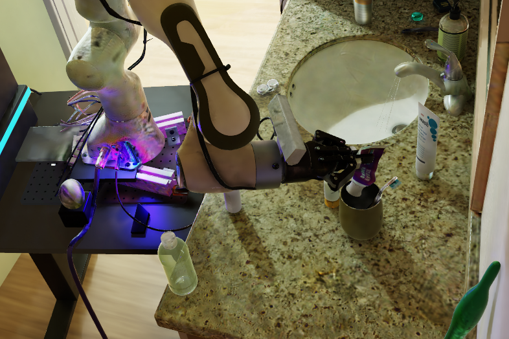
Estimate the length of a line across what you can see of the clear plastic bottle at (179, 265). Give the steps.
Physical span: about 5.7 cm
Edge pixels: (163, 271), (192, 262)
Apparent span = sqrt((192 - 163)^2 + (271 - 262)^2) = 30 px
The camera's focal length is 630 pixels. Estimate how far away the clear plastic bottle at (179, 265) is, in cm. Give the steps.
Distance = focal length * physical span / apparent span = 630 * 5.7 / 30 = 119.7 cm
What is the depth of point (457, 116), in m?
1.477
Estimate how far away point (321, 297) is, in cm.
119.6
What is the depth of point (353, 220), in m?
1.224
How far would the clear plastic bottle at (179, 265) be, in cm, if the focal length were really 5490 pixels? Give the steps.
Distance = focal length * physical span / apparent span = 5490 * 5.7 / 30 = 1043.1 cm
